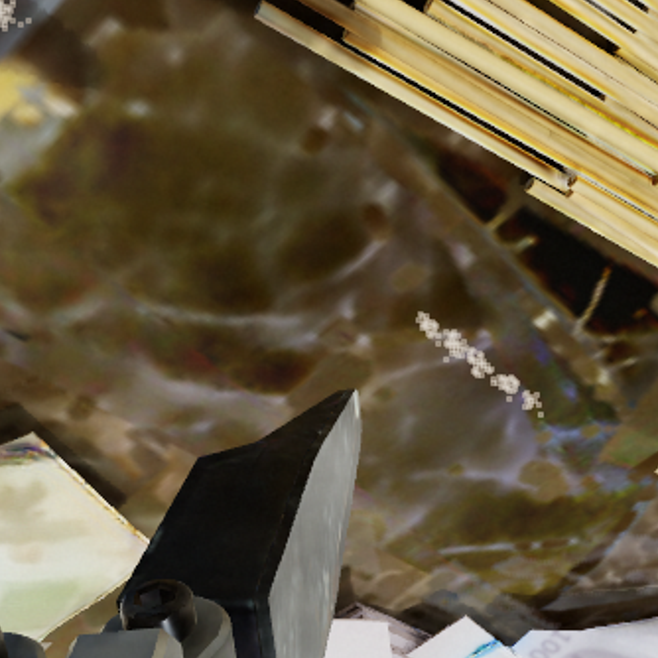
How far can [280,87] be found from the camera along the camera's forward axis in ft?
0.649

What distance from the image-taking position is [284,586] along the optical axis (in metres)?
0.089

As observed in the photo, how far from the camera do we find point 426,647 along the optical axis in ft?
1.021

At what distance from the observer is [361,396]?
0.832ft

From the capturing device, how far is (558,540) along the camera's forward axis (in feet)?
0.989

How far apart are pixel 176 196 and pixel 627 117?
0.300 ft

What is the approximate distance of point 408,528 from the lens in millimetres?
291

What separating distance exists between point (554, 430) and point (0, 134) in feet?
0.496

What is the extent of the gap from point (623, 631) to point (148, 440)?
6.47 inches

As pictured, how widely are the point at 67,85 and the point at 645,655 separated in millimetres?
239

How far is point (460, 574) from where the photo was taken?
1.011 ft

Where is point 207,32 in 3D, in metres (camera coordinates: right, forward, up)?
(-0.021, 0.190, 0.052)

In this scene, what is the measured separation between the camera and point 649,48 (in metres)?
0.190

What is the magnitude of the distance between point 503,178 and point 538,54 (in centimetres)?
3.1

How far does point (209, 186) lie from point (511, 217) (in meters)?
0.064

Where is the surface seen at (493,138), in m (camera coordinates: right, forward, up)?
(0.033, 0.201, 0.037)

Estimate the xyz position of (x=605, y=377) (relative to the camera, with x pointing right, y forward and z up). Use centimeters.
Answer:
(7.2, 25.6, -1.2)

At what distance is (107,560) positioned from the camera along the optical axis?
26.0 cm
